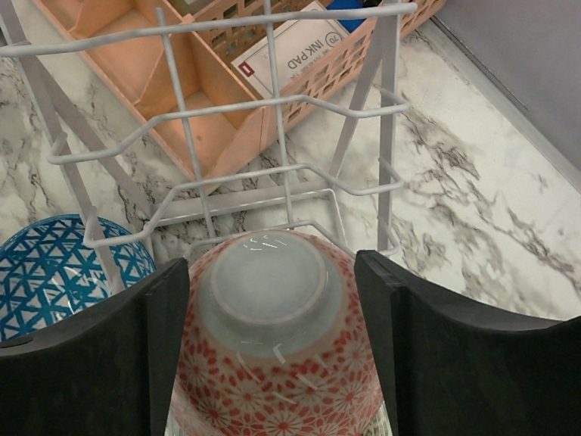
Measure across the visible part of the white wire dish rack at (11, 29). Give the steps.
True size ≈ 16.0 cm
Edges: (51, 147), (394, 147)
Apparent size = 394 - 51 = 343 px
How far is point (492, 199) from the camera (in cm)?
36.0
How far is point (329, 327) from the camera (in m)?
0.148
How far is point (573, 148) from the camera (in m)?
0.397
